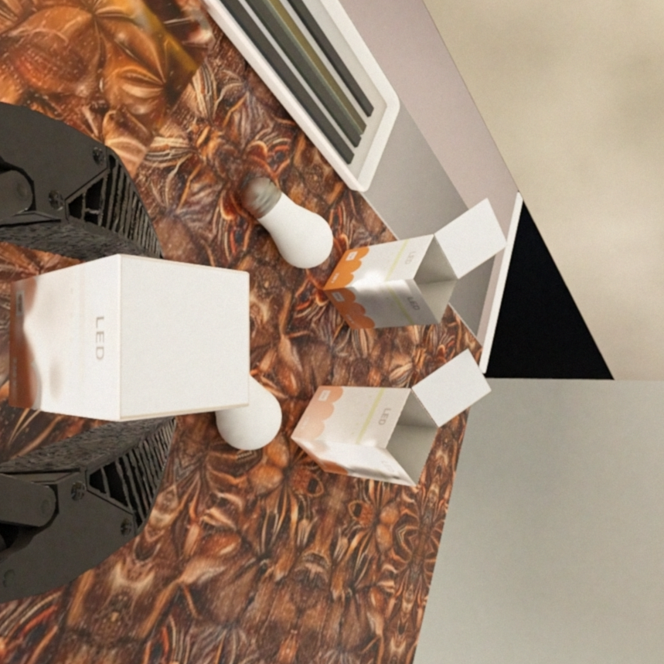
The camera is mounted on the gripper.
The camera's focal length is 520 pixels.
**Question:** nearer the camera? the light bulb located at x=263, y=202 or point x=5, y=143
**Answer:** Point x=5, y=143.

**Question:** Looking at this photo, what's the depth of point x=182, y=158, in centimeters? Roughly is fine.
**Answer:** ~33 centimeters.

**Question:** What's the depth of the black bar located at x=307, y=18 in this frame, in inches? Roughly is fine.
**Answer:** ~16 inches.

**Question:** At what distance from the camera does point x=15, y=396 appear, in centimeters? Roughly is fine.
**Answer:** ~20 centimeters.

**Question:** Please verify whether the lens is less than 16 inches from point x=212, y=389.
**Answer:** Yep.

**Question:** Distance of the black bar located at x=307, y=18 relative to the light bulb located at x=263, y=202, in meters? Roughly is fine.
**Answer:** ~0.18 meters.

